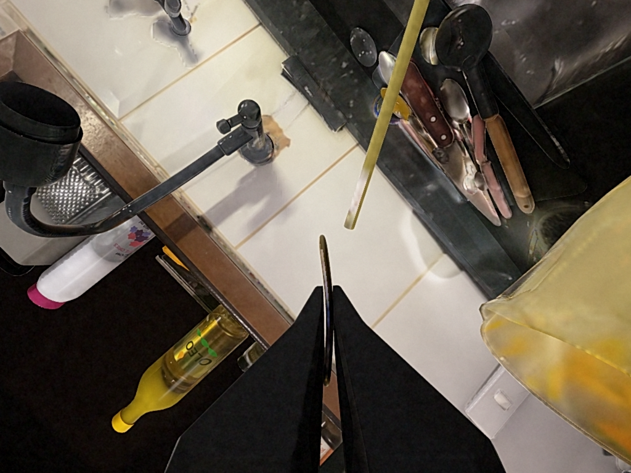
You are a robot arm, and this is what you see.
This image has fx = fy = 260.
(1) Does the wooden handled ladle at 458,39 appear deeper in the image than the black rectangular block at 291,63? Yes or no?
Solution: no
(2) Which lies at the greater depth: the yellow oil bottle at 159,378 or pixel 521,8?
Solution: It's the yellow oil bottle at 159,378.
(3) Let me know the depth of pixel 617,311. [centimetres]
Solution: It's roughly 13.7 centimetres from the lens.
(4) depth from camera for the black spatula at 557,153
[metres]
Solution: 0.284 metres or so.
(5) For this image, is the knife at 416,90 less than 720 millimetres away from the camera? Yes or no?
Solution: yes
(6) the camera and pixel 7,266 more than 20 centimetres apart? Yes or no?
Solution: yes
